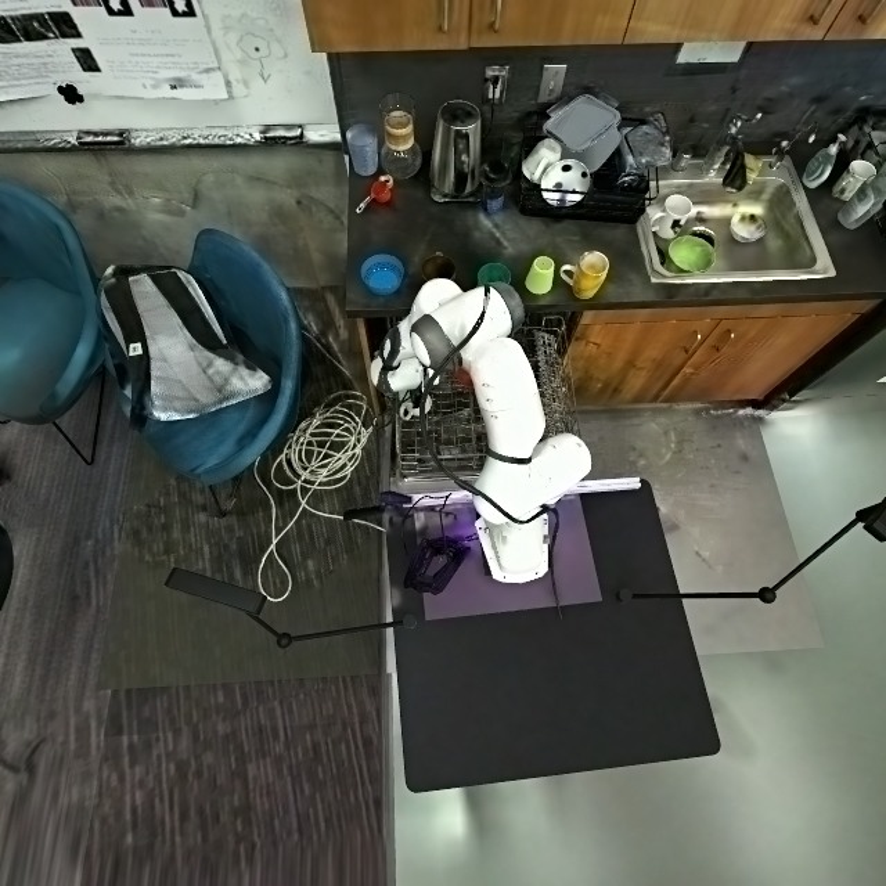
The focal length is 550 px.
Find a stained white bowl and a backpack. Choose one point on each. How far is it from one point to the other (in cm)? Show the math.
Stained white bowl: at (744, 224), depth ≈ 184.8 cm
Backpack: at (201, 360), depth ≈ 186.0 cm
Difference in the image plane ≈ 187.7 cm
Depth difference = 186.0 − 184.8 = 1.2 cm
Total distance = √(difference in the image plane² + depth difference²) = √(187.7² + 1.2²) = 187.7 cm
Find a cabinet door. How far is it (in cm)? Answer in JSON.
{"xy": [745, 344], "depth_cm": 188.4}
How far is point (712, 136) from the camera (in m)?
1.80
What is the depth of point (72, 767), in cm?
187.2
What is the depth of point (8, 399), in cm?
191.8
